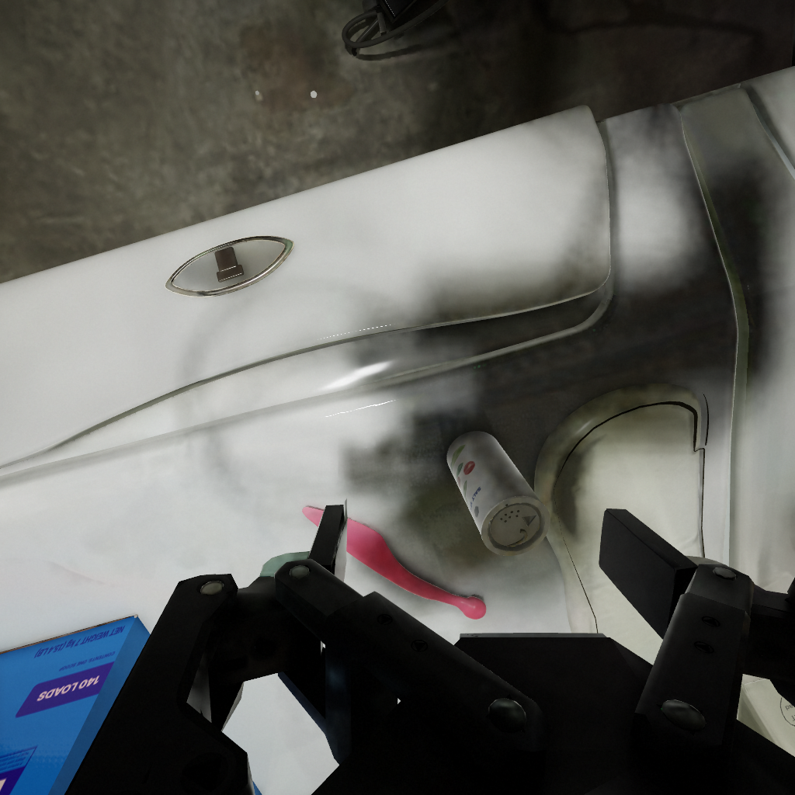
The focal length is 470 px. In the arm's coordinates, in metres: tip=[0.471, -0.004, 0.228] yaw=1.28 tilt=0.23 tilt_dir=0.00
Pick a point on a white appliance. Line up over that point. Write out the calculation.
White appliance: at (450, 209)
Where the gripper would land: (410, 352)
Offset right in the image: about 0.028 m
Offset up in the image: about 0.098 m
Image right, in the arm's axes = (cos(yaw), sin(yaw)) = (cos(1.28), sin(1.28)) = (0.287, 0.958)
Image up, in the arm's axes = (-sin(yaw), cos(yaw)) = (-0.958, 0.287)
Move = offset right * image right + offset up * image up = 0.028 * (0.287, 0.958) + 0.098 * (-0.958, 0.287) = (-0.086, 0.055) m
Target = tip + move = (0.471, -0.004) + (-0.086, 0.055) = (0.385, 0.051) m
Distance to move = sqrt((-0.086)^2 + 0.055^2) = 0.102 m
Lined up before the move (within 0.02 m)? 0.102 >= 0.02, so no
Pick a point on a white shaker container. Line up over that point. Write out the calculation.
White shaker container: at (501, 481)
Where the gripper would land: (410, 352)
Offset right in the image: about 0.047 m
Offset up in the image: about -0.051 m
Image right, in the arm's axes = (cos(yaw), sin(yaw)) = (cos(1.28), sin(1.28)) = (0.287, 0.958)
Image up, in the arm's axes = (-sin(yaw), cos(yaw)) = (-0.958, 0.287)
Move = offset right * image right + offset up * image up = 0.047 * (0.287, 0.958) + (-0.051) * (-0.958, 0.287) = (0.062, 0.030) m
Target = tip + move = (0.471, -0.004) + (0.062, 0.030) = (0.533, 0.026) m
Distance to move = sqrt(0.062^2 + 0.030^2) = 0.069 m
Lined up before the move (within 0.02 m)? 0.069 >= 0.02, so no
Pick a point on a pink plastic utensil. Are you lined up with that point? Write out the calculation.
Pink plastic utensil: at (384, 564)
Where the gripper would land: (410, 352)
Offset right in the image: about -0.019 m
Offset up in the image: about -0.164 m
Image right, in the arm's axes = (cos(yaw), sin(yaw)) = (cos(1.28), sin(1.28)) = (0.287, 0.958)
Image up, in the arm's axes = (-sin(yaw), cos(yaw)) = (-0.958, 0.287)
Move = offset right * image right + offset up * image up = -0.019 * (0.287, 0.958) + (-0.164) * (-0.958, 0.287) = (0.152, -0.065) m
Target = tip + move = (0.471, -0.004) + (0.152, -0.065) = (0.623, -0.069) m
Distance to move = sqrt(0.152^2 + (-0.065)^2) = 0.165 m
Lined up (within 0.02 m)? 0.165 >= 0.02, so no
